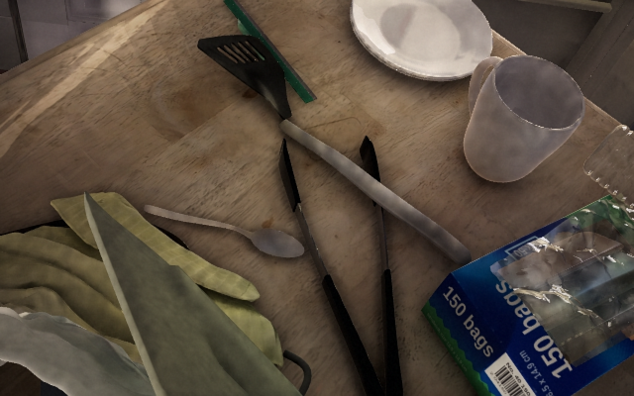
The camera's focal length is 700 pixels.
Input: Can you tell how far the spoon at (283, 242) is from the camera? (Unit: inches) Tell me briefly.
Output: The camera is separated from the spoon at (283, 242) by 25.2 inches.
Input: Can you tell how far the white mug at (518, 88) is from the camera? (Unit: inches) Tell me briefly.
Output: The camera is separated from the white mug at (518, 88) by 28.1 inches.
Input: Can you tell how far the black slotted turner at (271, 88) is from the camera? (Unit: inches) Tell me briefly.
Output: The camera is separated from the black slotted turner at (271, 88) by 28.2 inches.
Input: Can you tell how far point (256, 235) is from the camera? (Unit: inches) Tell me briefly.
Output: The camera is separated from point (256, 235) by 24.9 inches.
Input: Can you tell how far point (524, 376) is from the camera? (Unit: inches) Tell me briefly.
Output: The camera is separated from point (524, 376) by 21.0 inches.
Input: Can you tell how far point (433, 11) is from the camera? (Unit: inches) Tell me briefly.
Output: The camera is separated from point (433, 11) by 33.5 inches.
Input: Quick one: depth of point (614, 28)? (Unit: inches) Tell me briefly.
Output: Measured from the camera, point (614, 28) is 44.6 inches away.
